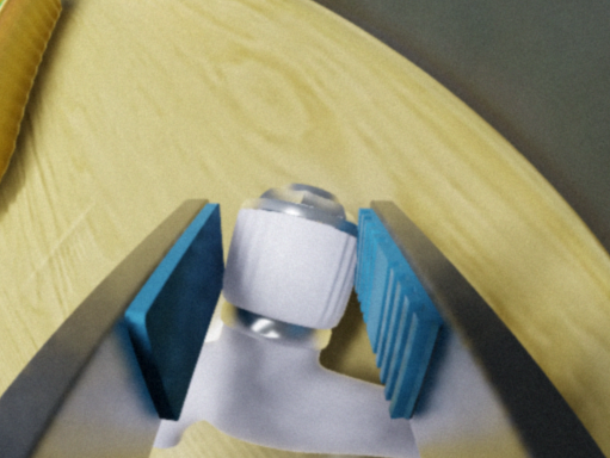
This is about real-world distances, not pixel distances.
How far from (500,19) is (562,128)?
4.6cm

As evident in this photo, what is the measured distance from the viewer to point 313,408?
0.071 metres

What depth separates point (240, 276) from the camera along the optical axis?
7.7 cm

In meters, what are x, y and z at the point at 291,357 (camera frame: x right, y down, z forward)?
(-0.003, 0.030, 0.075)

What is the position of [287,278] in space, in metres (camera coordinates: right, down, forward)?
(-0.004, 0.011, 0.073)

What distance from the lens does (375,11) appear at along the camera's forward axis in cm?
13.5

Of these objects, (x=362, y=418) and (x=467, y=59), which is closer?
(x=362, y=418)

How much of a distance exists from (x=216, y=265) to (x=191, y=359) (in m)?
0.027

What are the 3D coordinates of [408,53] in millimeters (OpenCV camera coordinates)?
(50, -84, 142)

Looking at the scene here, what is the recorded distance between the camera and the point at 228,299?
0.261 ft

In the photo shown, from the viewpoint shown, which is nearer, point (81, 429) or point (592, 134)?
point (81, 429)

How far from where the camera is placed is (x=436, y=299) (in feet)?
0.137

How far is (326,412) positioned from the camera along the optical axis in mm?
71

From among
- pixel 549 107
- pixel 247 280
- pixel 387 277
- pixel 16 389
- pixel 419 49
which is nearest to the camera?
pixel 16 389

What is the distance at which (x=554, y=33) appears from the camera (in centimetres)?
7.3

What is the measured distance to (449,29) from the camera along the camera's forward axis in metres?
0.109

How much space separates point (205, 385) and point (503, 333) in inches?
2.66

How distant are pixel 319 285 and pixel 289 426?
0.034 m

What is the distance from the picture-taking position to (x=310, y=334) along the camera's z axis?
0.076 metres

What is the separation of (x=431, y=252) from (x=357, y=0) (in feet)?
0.463

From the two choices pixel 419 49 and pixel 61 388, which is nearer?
pixel 61 388

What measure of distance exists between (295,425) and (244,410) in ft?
0.040

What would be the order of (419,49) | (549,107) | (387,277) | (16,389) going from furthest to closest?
1. (419,49)
2. (549,107)
3. (387,277)
4. (16,389)
